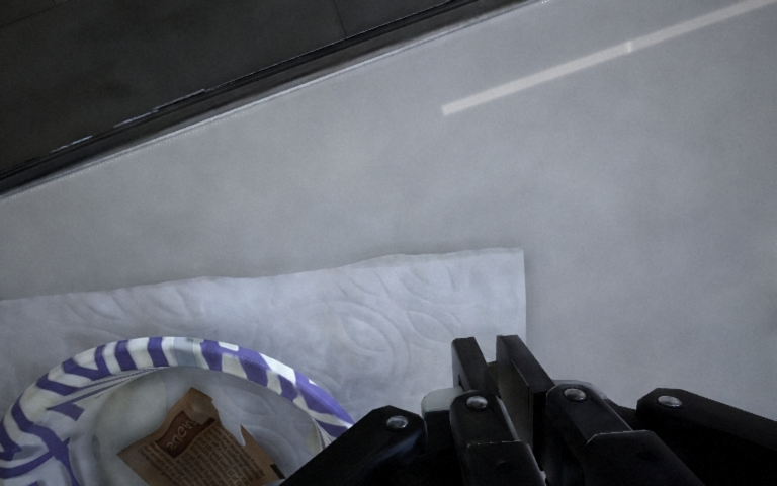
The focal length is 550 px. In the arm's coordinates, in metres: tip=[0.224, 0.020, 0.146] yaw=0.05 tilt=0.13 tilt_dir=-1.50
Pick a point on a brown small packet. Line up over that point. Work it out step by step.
Brown small packet: pixel (179, 444)
Spot straight below the gripper: (450, 285)
Gap right in the image ≈ -0.119 m
Gap up in the image ≈ -0.065 m
Image right, in the arm's axes = (cos(yaw), sin(yaw)) = (cos(0.05), sin(0.05)) = (0.999, 0.050)
Image up, in the arm's axes = (-sin(yaw), cos(yaw)) = (-0.050, 0.999)
Move = gap right * image right + gap up * image up = -0.119 * (0.999, 0.050) + (-0.065) * (-0.050, 0.999) = (-0.116, -0.071) m
Target = tip + move = (0.224, 0.020) + (-0.116, -0.071) = (0.108, -0.051) m
Distance to move = sqrt((-0.116)^2 + (-0.071)^2) = 0.136 m
Lined up already (within 0.02 m)? 0.136 >= 0.02, so no
